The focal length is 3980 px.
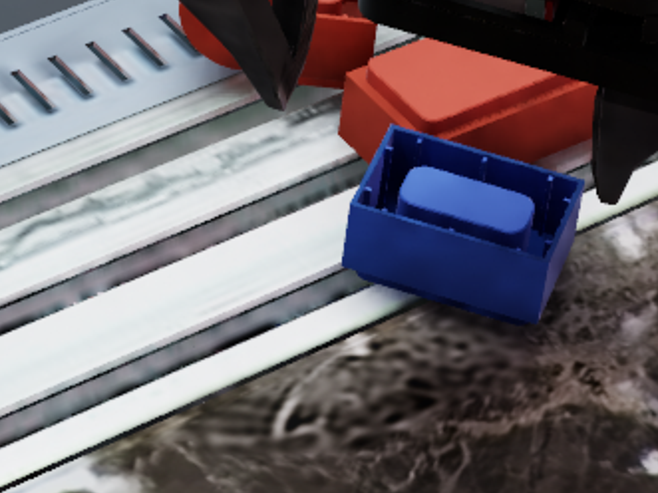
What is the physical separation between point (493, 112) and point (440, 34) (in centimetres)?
15.8

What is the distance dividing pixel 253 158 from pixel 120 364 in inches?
3.15

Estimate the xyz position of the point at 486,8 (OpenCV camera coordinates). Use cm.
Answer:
(3.1, -4.6, 77.8)

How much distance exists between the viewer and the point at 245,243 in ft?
3.050

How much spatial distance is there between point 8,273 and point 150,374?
4.1 cm

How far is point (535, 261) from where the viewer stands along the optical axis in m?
0.900

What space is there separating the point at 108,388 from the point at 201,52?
0.102m

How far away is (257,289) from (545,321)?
6.7 centimetres

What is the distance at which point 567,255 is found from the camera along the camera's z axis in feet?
3.053

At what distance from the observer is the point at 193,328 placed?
2.974 feet

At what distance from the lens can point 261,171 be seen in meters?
0.950

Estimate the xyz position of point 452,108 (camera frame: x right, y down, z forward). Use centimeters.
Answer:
(2.9, -3.3, 93.7)

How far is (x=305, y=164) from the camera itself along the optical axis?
953mm

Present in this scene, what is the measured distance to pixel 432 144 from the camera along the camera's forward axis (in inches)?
36.57

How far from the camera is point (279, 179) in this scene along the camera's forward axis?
0.948 metres

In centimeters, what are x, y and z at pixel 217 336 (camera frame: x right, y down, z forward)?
(-2.6, 2.1, 91.5)

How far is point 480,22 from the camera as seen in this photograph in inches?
30.75

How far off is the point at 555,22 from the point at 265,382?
15.2cm
